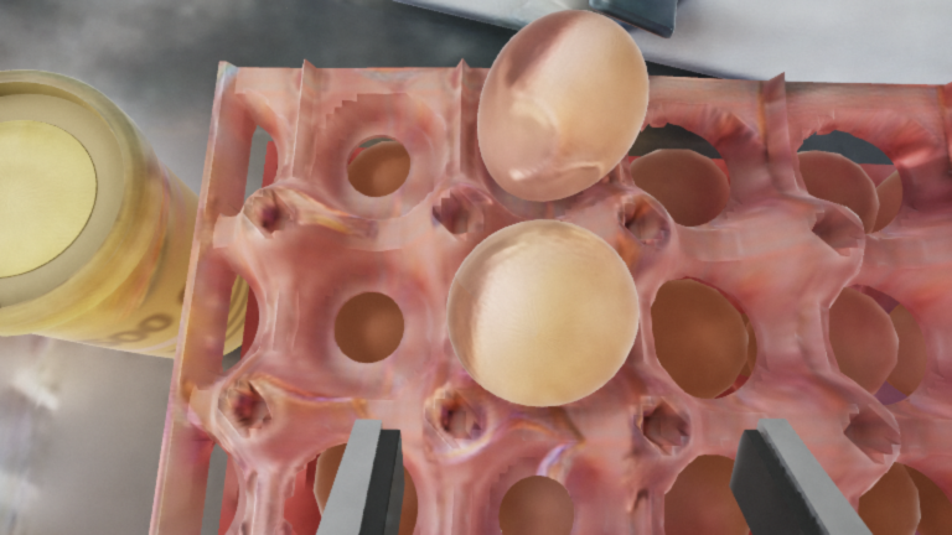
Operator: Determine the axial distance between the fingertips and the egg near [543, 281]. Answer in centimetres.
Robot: about 3.3 cm
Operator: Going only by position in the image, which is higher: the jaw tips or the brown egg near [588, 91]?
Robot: the brown egg near [588, 91]
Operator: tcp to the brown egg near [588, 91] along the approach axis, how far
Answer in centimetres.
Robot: about 6.7 cm
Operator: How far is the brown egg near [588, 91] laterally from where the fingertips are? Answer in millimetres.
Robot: 11 mm to the right
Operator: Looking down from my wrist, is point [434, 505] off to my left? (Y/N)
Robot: Y
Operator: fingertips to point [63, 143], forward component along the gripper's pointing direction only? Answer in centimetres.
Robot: about 10.0 cm
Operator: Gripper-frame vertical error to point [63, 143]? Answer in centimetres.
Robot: 2.2 cm up
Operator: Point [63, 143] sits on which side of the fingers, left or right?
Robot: left
